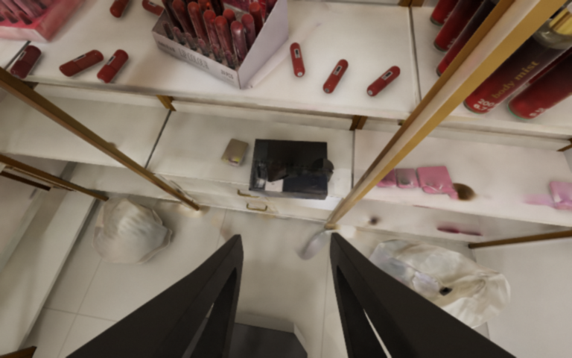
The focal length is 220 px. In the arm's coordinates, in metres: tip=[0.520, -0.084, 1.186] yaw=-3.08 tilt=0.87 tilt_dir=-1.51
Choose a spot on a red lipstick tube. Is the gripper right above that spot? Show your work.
Red lipstick tube: pixel (302, 70)
Going straight down, the gripper lands at: (290, 268)
Error right in the picture: about 0.032 m
Error up in the picture: about 0.329 m
Picture right, in the arm's axes = (cos(yaw), sin(yaw)) = (cos(-3.08), sin(-3.08)) = (-0.998, -0.062)
Picture up, in the arm's axes = (-sin(yaw), cos(yaw)) = (0.062, -0.998)
Move = error right * picture right + error up * picture up = 0.032 * (-0.998, -0.062) + 0.329 * (0.062, -0.998) = (-0.012, -0.330) m
Goal = tip + move = (0.520, -0.084) + (-0.012, -0.330) = (0.508, -0.414) m
Length of the move = sqrt((-0.012)^2 + (-0.330)^2) = 0.330 m
Lined up (within 0.02 m)? 0.330 >= 0.02, so no
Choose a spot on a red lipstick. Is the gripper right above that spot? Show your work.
Red lipstick: pixel (223, 39)
Going straight down, the gripper lands at: (290, 268)
Error right in the picture: about -0.108 m
Error up in the picture: about 0.370 m
Picture right, in the arm's axes = (cos(yaw), sin(yaw)) = (cos(-3.08), sin(-3.08)) = (-0.998, -0.062)
Picture up, in the arm's axes = (-sin(yaw), cos(yaw)) = (0.062, -0.998)
Move = error right * picture right + error up * picture up = -0.108 * (-0.998, -0.062) + 0.370 * (0.062, -0.998) = (0.131, -0.363) m
Goal = tip + move = (0.520, -0.084) + (0.131, -0.363) = (0.651, -0.447) m
Length of the move = sqrt(0.131^2 + (-0.363)^2) = 0.386 m
Lined up (within 0.02 m)? 0.386 >= 0.02, so no
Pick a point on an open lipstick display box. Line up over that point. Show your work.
Open lipstick display box: pixel (252, 65)
Going straight down, the gripper lands at: (290, 268)
Error right in the picture: about -0.060 m
Error up in the picture: about 0.340 m
Picture right, in the arm's axes = (cos(yaw), sin(yaw)) = (cos(-3.08), sin(-3.08)) = (-0.998, -0.062)
Picture up, in the arm's axes = (-sin(yaw), cos(yaw)) = (0.062, -0.998)
Move = error right * picture right + error up * picture up = -0.060 * (-0.998, -0.062) + 0.340 * (0.062, -0.998) = (0.081, -0.336) m
Goal = tip + move = (0.520, -0.084) + (0.081, -0.336) = (0.601, -0.420) m
Length of the move = sqrt(0.081^2 + (-0.336)^2) = 0.346 m
Lined up already (within 0.02 m)? 0.346 >= 0.02, so no
